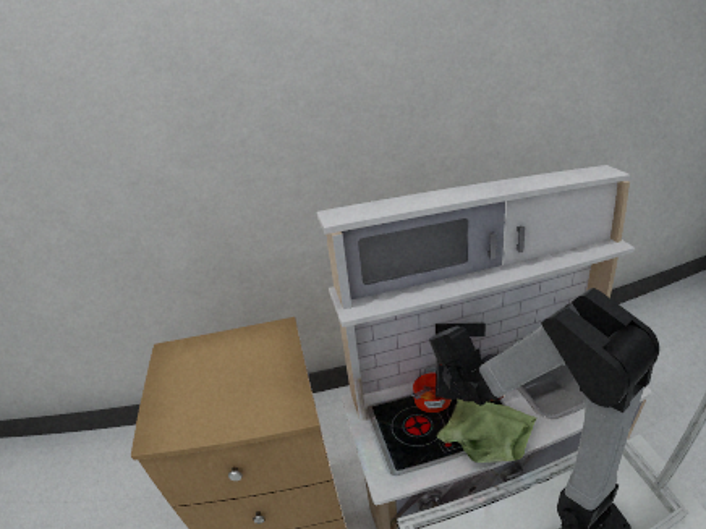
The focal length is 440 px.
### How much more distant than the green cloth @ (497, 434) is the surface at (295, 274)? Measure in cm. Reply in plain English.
by 66.9cm

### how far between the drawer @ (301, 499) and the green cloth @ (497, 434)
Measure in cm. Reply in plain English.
About 41.1cm.

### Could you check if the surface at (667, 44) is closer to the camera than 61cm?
No.

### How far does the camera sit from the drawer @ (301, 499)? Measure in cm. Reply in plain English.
It's about 79.6cm away.

